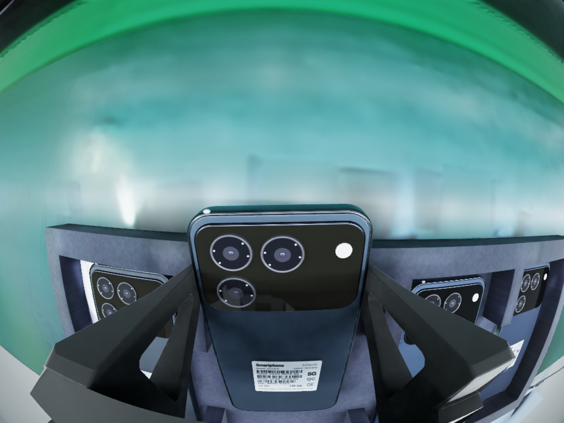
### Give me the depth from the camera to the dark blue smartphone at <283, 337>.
11.4 cm or so.

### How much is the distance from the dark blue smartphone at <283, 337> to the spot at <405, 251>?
Around 7.9 cm, point to point.

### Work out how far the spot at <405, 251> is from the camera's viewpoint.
Looks like 12.0 cm.

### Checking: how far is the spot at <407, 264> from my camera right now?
The spot at <407, 264> sits about 12.0 cm away.

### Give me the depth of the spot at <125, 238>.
That's 12.1 cm.

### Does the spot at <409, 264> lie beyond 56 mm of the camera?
Yes.

